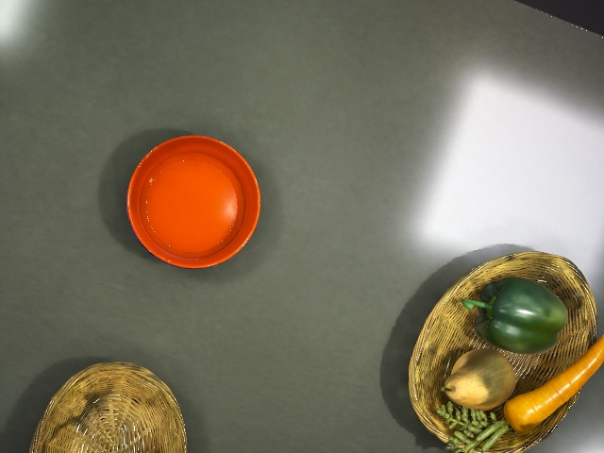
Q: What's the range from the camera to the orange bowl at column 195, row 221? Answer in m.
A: Approx. 2.14 m.
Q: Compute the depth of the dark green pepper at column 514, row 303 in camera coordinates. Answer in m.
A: Approx. 2.08 m.
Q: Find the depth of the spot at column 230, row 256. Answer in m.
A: Approx. 2.10 m.
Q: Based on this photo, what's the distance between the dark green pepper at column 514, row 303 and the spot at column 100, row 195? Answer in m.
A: Approx. 0.45 m.
